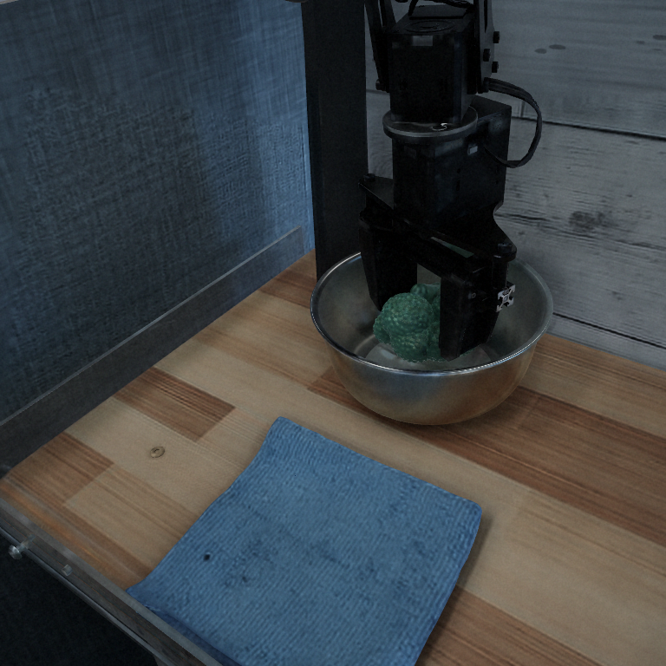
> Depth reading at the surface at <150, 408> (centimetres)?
Approx. 35.2 cm
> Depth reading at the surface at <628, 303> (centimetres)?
Approx. 33.9 cm
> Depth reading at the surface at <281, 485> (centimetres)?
Approx. 29.5 cm
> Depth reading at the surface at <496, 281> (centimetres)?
Approx. 27.8 cm
